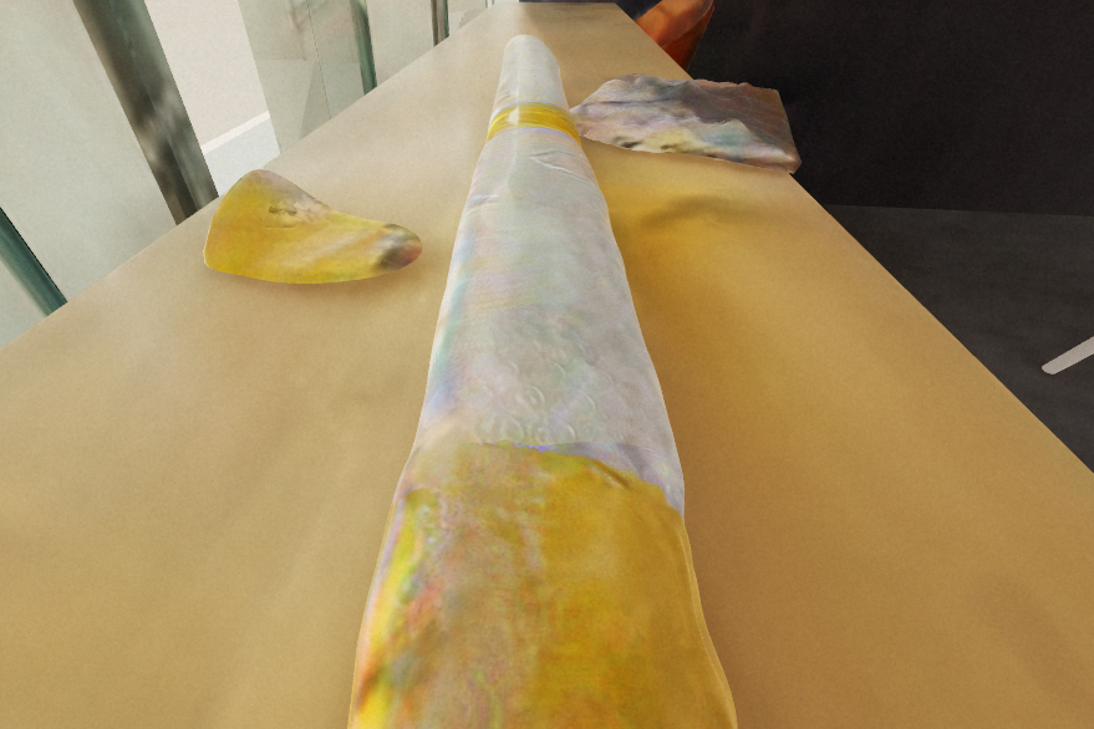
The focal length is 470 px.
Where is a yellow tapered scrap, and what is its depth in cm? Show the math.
Position in the image: (346, 248)
Opposite edges: (215, 213), (410, 262)
Span in the image = sqrt((410 - 215)^2 + (262 - 213)^2) = 201 px
True span: about 12.0 cm
Distance from the camera = focal length * true span / span in the image = 470 * 12.0 / 201 = 28.1 cm
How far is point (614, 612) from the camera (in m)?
0.075
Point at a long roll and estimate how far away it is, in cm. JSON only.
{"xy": [551, 500], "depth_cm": 9.2}
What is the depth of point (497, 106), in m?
0.365
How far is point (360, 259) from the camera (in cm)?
25.7
